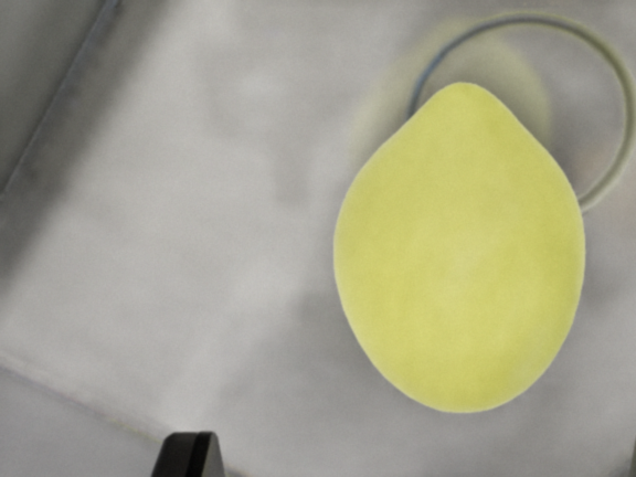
**Question:** Is the spot at pixel (x=192, y=7) sitting left or right of the fingertips?
**Answer:** left

**Question:** Does the spot at pixel (x=288, y=277) sit on the left-hand side of the gripper in this picture? Yes or no?
**Answer:** Yes

**Question:** Should the hand be moved left or right to match up with the spot at pixel (x=6, y=313)?
**Answer:** left

**Question:** What's the left-right and up-down distance between where the gripper is pointing and the yellow lemon at (x=419, y=277), in inches?
**Answer:** 0.0 left and 1.0 up

